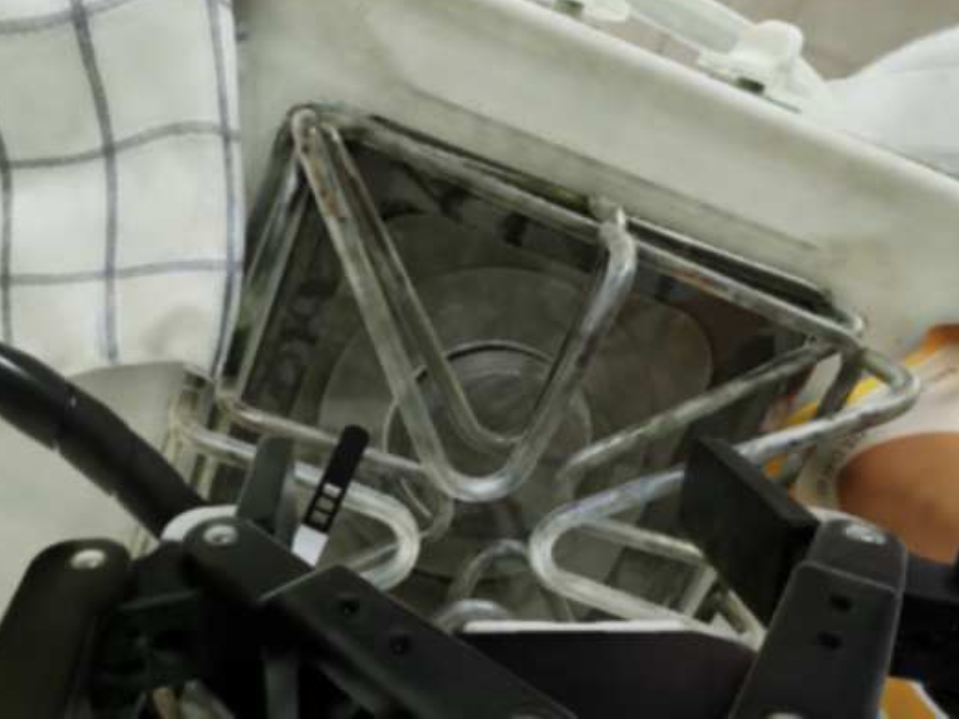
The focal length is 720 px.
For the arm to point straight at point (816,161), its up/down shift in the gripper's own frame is 6.2 cm up.
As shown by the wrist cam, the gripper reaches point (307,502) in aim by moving down.
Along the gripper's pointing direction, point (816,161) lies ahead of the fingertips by 10.5 cm.
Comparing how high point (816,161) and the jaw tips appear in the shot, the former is higher.
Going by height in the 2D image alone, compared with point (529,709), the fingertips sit higher.
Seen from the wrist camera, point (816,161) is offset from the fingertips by 13.6 cm right.
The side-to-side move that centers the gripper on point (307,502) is 5.1 cm left.
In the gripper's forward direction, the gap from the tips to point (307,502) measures 13.2 cm.
